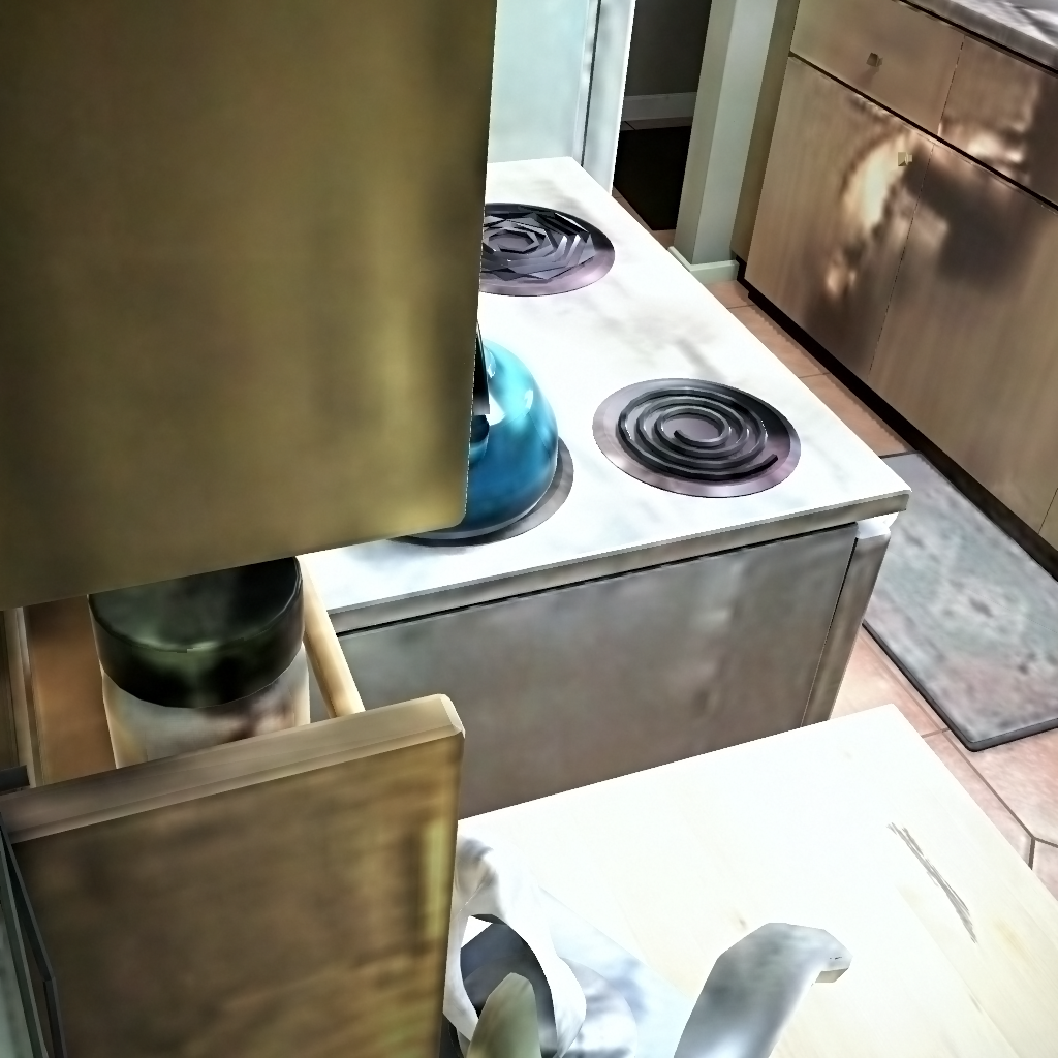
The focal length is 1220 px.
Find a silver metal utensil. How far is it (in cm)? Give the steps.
Location: (761, 986)
Edges: (714, 961), (787, 1026)
Size in pixels = √((787 − 714)² + (1026 − 961)²) = 98 px
Physical size ≈ 3.2 cm
Distance from the camera = focal length × physical size ÷ size in pixels = 1220 × 3.2 ÷ 98 = 39.8 cm
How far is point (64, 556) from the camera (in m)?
0.190
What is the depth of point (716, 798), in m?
0.784
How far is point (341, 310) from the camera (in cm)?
18.2
